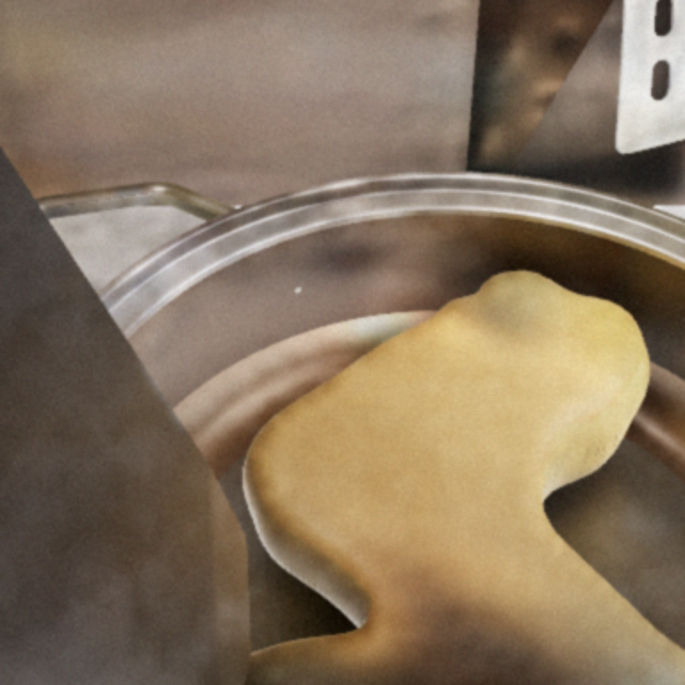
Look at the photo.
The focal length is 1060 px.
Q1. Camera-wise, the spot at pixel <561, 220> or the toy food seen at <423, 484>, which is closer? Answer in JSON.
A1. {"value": "toy food seen at <423, 484>"}

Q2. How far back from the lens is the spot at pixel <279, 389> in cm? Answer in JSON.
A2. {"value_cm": 15.1}

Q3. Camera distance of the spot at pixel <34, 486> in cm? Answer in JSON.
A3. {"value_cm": 4.5}

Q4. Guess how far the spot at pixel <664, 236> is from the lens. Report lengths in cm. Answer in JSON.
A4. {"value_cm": 13.6}

